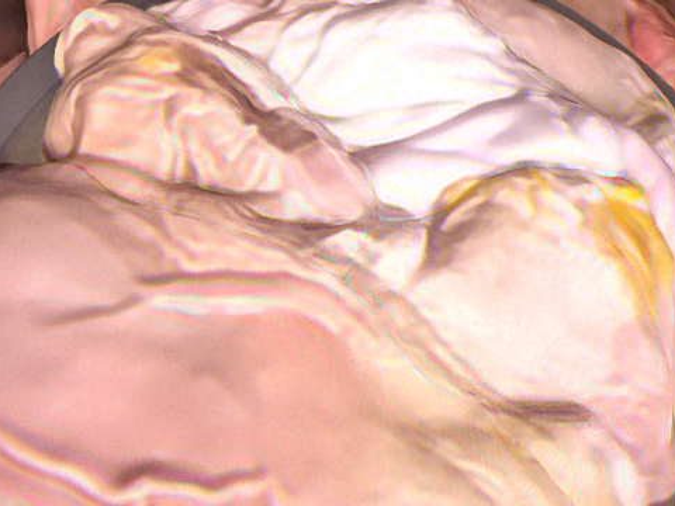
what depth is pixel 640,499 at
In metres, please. roughly 0.203 m
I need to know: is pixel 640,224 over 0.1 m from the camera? yep
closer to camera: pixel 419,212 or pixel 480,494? pixel 480,494
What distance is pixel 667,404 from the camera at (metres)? roughly 0.203 m
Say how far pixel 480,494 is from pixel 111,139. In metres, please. roughly 0.162 m
